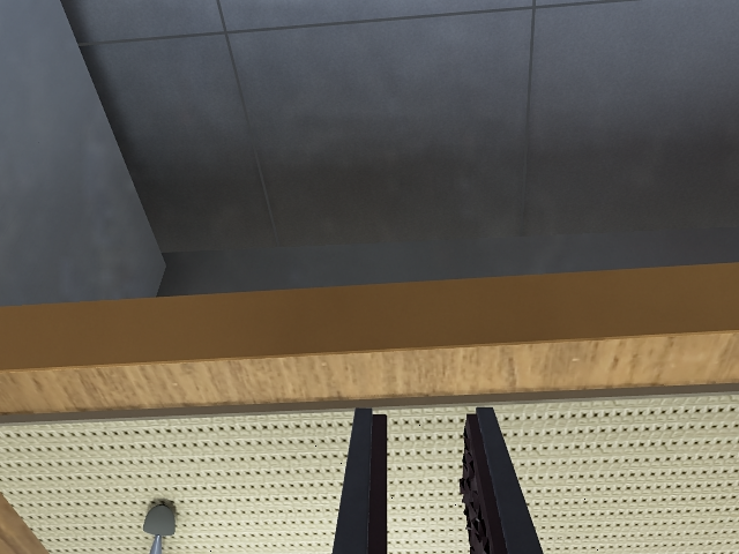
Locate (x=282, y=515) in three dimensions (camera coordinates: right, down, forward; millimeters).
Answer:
(-36, 99, 300)

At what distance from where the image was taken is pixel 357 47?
37.64 inches

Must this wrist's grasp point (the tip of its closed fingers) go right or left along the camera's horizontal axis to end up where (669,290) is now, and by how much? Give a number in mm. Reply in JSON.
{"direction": "right", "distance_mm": 90}

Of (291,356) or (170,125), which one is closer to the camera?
(291,356)

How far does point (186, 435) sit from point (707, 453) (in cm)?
19.2

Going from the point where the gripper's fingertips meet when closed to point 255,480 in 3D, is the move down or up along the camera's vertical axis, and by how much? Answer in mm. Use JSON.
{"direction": "down", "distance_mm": 43}

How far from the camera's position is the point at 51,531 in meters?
0.31

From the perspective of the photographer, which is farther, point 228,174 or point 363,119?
point 228,174

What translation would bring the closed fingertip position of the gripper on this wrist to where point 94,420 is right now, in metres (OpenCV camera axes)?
(-0.109, 0.015, 0.108)

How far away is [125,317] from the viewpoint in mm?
259

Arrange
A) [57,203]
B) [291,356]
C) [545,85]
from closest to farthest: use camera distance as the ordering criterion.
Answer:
[291,356] < [57,203] < [545,85]

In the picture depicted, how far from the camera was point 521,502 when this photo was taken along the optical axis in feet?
0.39

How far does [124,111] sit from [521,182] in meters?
0.59

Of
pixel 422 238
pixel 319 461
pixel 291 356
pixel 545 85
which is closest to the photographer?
pixel 291 356

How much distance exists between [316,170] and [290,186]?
0.172ft

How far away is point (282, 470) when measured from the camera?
0.28 m

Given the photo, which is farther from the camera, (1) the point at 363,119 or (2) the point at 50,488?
(1) the point at 363,119

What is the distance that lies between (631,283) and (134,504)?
21.3cm

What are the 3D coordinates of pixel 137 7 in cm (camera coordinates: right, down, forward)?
(-29.6, -34.5, 92.6)

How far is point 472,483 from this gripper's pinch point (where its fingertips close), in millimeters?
21

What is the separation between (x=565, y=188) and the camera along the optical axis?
1.11 metres

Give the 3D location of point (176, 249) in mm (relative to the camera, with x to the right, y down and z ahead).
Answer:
(-323, -45, 1209)

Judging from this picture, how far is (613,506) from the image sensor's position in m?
0.29

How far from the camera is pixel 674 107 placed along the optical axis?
3.300ft

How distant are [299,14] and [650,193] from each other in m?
0.59

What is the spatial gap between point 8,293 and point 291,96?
465mm

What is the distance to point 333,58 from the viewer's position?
3.173ft
